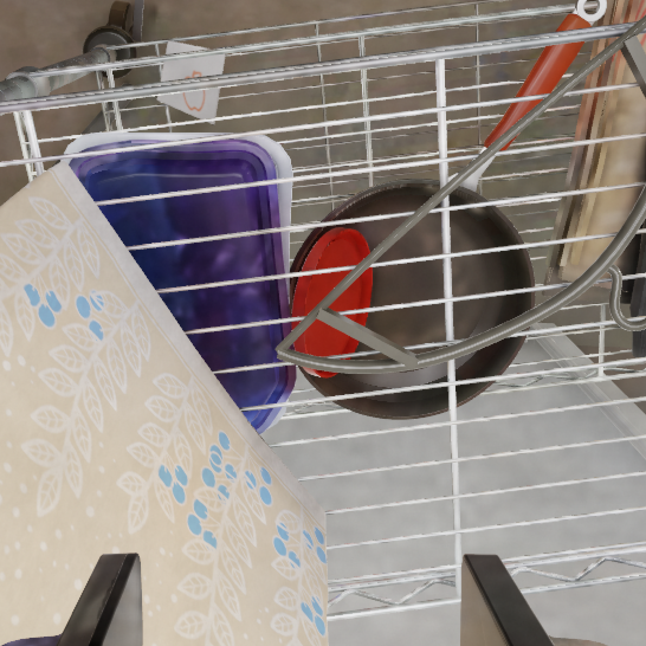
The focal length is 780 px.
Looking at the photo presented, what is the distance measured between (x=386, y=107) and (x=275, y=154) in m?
0.842

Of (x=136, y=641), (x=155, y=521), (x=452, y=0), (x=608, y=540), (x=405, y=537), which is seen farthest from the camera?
(x=452, y=0)

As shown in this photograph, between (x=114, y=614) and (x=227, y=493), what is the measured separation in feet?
1.076

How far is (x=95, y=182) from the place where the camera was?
0.621 m

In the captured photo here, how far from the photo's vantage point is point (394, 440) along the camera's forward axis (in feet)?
3.806

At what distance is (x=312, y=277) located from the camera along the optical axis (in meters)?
0.698

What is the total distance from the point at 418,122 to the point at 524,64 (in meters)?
0.216

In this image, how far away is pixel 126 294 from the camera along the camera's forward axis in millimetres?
440

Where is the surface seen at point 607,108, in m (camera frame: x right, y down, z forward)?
(0.269, -0.204, 0.748)

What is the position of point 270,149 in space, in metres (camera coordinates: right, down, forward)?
(-0.044, -0.144, 0.639)

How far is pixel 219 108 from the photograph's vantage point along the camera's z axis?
1391mm

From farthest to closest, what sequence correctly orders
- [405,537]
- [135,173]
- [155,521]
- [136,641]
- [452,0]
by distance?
[452,0] > [135,173] > [405,537] > [155,521] > [136,641]

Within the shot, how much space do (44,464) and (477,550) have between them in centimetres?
72.2

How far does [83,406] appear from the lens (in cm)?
36.1

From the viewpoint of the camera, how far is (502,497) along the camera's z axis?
1.053 meters

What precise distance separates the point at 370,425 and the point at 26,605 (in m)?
0.928

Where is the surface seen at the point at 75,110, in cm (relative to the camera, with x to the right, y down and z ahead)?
(-44.6, -38.3, 136.2)

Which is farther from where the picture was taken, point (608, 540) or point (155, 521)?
point (608, 540)

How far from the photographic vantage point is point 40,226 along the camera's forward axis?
38.6 centimetres

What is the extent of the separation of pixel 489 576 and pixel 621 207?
723mm

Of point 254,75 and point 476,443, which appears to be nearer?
point 254,75

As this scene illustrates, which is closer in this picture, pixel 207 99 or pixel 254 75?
pixel 254 75

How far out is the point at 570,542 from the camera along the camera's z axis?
97.9 cm
